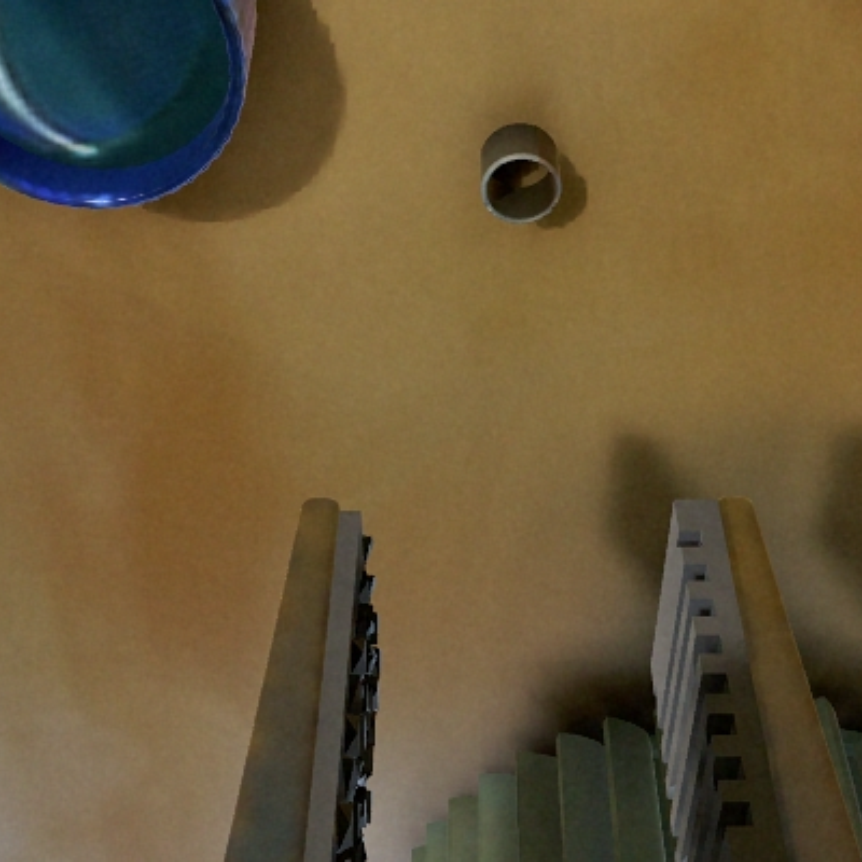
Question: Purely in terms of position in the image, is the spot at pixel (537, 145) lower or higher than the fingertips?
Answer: Higher

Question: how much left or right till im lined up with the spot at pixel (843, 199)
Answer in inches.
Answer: Right by 1.9in

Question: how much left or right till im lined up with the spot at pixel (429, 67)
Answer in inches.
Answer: Left by 0.4in

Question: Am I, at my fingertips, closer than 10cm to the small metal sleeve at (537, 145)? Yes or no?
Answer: Yes

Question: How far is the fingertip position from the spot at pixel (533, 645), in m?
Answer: 0.128m

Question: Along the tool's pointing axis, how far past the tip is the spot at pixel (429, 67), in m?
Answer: 0.076m

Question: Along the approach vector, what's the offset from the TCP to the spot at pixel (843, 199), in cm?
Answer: 7.7cm

